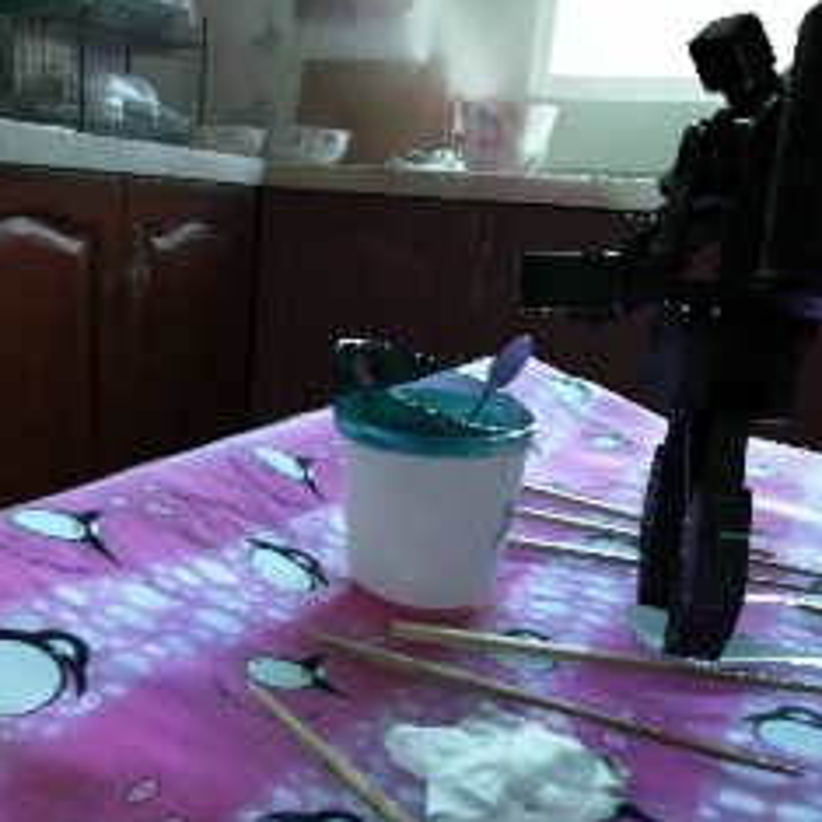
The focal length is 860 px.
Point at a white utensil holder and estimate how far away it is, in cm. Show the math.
Pixel: (400, 494)
Opposite edges: (343, 462), (517, 505)
Size in the image = √((517 − 343)² + (505 − 462)²) = 179 px
True size ≈ 10.8 cm
Depth = focal length × true size ÷ size in the image = 860 × 10.8 ÷ 179 = 51.9 cm
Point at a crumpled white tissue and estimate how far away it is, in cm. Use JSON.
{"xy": [508, 795], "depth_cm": 33.1}
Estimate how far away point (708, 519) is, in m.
0.42
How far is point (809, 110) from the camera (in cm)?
32.6
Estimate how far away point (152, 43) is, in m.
2.02
